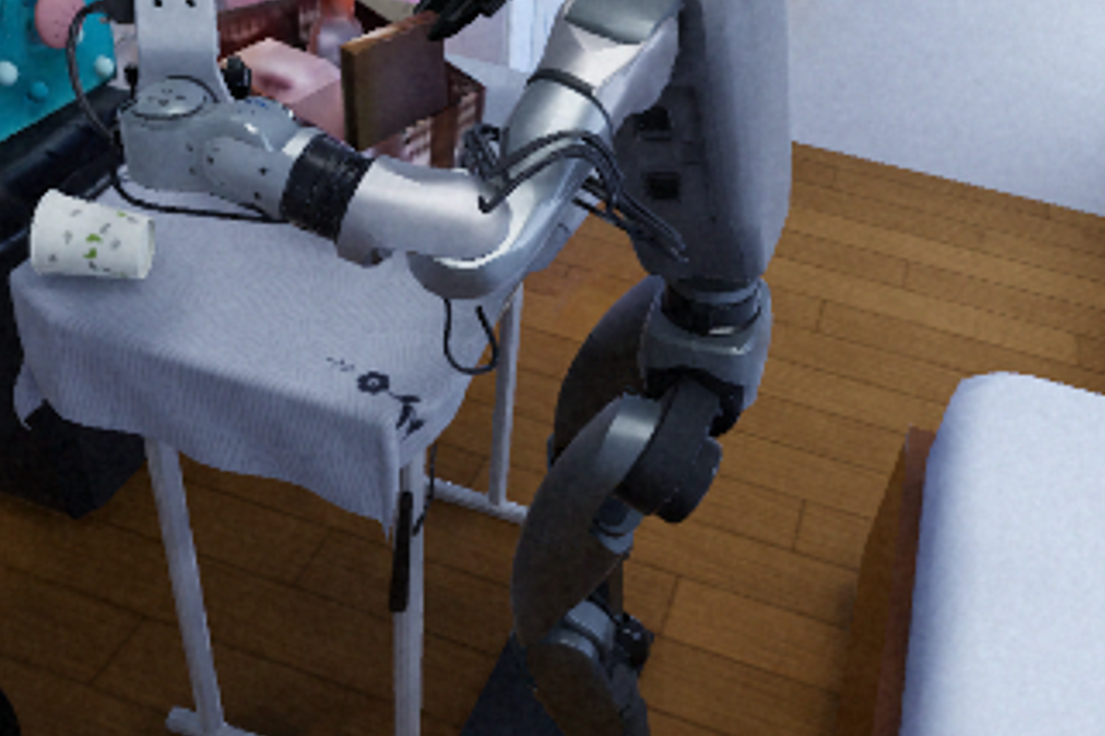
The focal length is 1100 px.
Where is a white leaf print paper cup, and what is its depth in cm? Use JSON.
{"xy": [84, 245], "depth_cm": 89.4}
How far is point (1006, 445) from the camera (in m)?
1.276
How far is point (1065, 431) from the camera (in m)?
1.308
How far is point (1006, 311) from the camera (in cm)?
238.5
